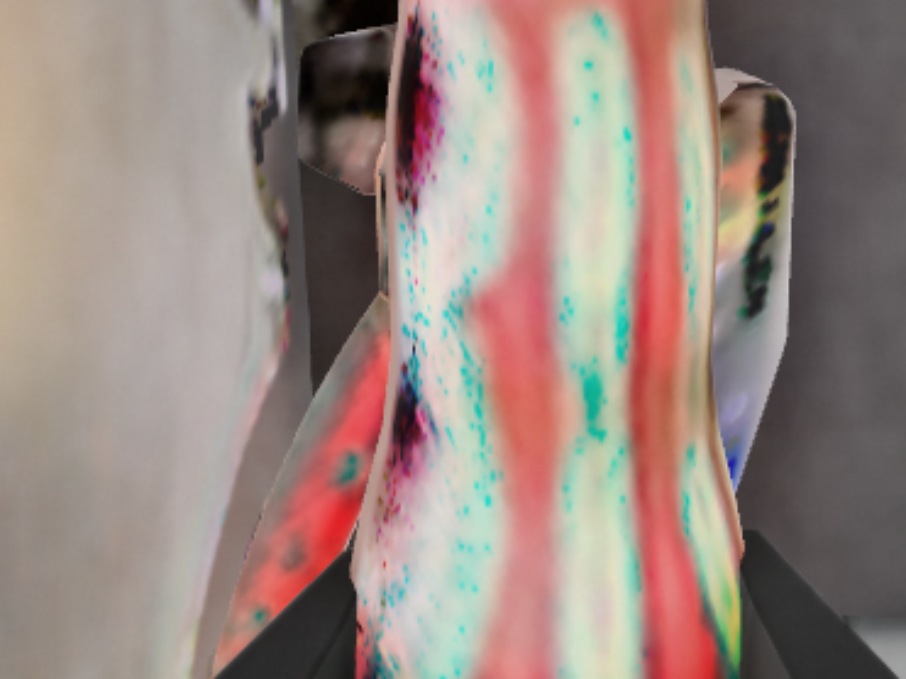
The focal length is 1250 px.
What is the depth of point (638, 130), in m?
0.09
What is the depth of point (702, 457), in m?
0.10
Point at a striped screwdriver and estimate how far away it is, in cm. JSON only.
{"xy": [553, 142], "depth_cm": 8.4}
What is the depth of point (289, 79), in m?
0.18
